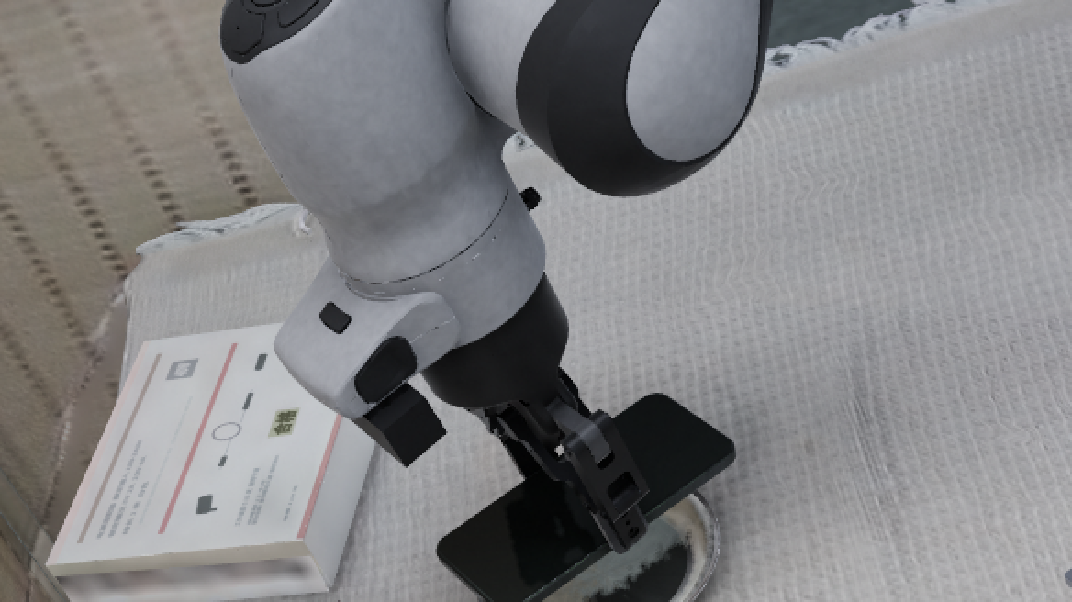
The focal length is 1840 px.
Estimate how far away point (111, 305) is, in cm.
154.3
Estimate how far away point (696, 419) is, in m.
0.99
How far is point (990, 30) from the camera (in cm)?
126.0
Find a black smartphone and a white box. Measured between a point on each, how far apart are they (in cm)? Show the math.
Black smartphone: at (525, 560), depth ≈ 95.1 cm
White box: at (259, 470), depth ≈ 109.9 cm
Offset across the image ≈ 16.6 cm
Depth offset = 109.9 − 95.1 = 14.8 cm
Total distance = √(offset across the image² + depth offset²) = √(16.6² + 14.8²) = 22.2 cm
